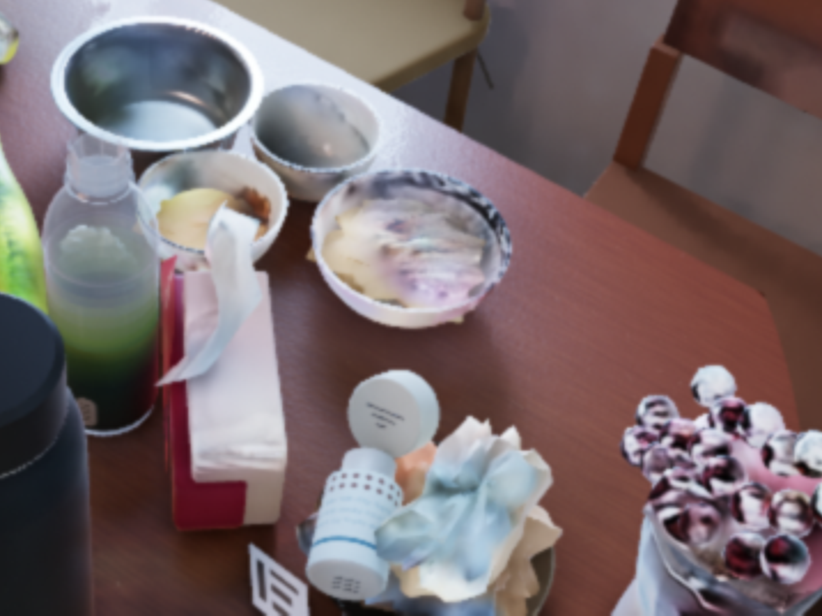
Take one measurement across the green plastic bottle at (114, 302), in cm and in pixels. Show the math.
Real span ≈ 6.8 cm
Edge pixels: (46, 302), (157, 302)
Span in pixels = 157 − 46 = 111 px
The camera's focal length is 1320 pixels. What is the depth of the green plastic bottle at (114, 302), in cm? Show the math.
Distance = focal length × real span / span in pixels = 1320 × 6.8 / 111 = 80.9 cm
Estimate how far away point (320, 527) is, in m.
0.791
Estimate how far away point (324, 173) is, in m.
1.028
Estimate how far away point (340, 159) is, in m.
1.116
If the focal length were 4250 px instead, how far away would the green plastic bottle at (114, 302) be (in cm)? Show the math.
Distance = focal length × real span / span in pixels = 4250 × 6.8 / 111 = 260.4 cm
